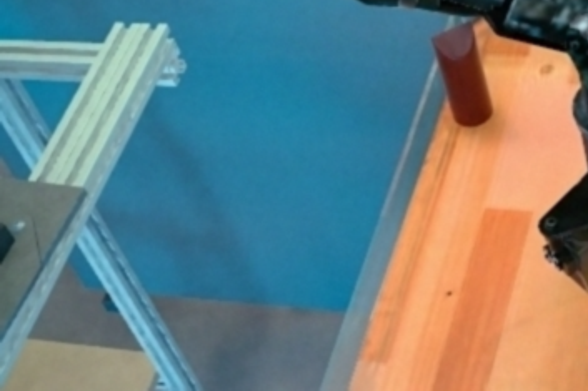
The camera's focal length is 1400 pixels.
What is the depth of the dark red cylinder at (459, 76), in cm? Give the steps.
Physical span ≈ 2.7 cm
Edge pixels: (443, 81), (484, 70)
Apparent span = √((484 - 443)² + (81 - 70)²) = 42 px
Depth = focal length × physical span / apparent span = 1400 × 2.7 / 42 = 90.0 cm
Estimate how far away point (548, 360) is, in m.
0.775
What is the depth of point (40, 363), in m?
1.327
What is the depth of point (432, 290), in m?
0.824
